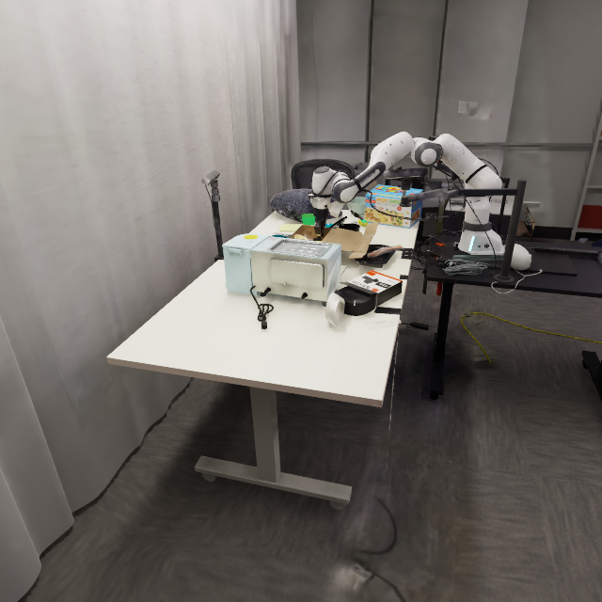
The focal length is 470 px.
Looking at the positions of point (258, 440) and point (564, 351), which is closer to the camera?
point (258, 440)

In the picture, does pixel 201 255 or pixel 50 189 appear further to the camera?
pixel 201 255

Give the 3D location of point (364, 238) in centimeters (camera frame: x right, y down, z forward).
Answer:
(30.3, -29.8, 225.8)

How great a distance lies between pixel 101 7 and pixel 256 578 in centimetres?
213.9

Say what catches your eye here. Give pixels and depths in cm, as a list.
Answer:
- light blue toaster oven [323, 264]: 175.6 cm
- brown cardboard box [338, 235]: 228.2 cm

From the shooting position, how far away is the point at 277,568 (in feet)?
5.604

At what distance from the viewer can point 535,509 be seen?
1.903 m

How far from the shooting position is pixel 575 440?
2.234 m

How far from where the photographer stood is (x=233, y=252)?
1.887 metres

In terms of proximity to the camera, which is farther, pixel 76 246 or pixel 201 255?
pixel 201 255

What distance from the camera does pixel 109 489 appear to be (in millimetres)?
2045

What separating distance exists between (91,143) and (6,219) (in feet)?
1.600

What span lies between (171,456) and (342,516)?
0.843m

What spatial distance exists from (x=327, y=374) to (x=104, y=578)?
1120 mm

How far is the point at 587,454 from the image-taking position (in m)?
2.154

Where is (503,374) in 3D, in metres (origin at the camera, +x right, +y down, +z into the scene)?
(1.159, 0.422, 2.706)

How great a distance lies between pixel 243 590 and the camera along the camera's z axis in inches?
64.62

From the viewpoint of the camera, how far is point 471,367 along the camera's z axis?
2779mm
